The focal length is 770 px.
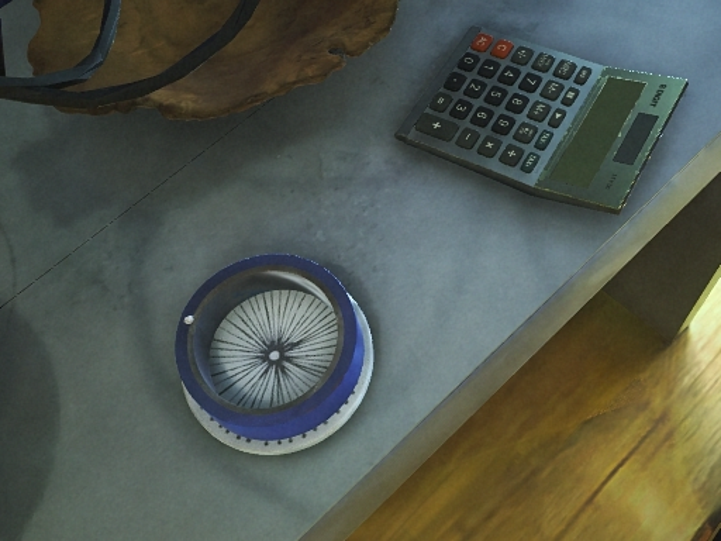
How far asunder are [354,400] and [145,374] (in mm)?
119

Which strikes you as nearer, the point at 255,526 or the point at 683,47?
the point at 255,526

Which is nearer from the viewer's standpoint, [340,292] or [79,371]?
[340,292]

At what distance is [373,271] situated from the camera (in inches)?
17.19

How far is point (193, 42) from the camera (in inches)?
20.42

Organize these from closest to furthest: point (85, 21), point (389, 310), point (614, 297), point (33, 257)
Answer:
point (389, 310) < point (33, 257) < point (85, 21) < point (614, 297)

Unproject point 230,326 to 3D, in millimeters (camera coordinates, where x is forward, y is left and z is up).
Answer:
(421, 71, -30)

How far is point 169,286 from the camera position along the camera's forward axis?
447 millimetres

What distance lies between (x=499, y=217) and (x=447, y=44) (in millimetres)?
138

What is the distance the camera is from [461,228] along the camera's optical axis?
44.3 cm

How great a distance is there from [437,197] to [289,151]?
0.326 feet

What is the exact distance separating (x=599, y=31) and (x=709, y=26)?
0.224 feet

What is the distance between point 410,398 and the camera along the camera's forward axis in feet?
1.311

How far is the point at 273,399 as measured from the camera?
0.399 m

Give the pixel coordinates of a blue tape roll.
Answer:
(299,274)

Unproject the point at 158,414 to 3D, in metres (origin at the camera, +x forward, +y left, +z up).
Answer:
(0.411, 0.108, -0.077)

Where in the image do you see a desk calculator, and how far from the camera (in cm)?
(493, 89), 46.6 cm

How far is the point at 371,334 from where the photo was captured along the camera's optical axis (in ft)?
1.374

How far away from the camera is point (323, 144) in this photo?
482 millimetres
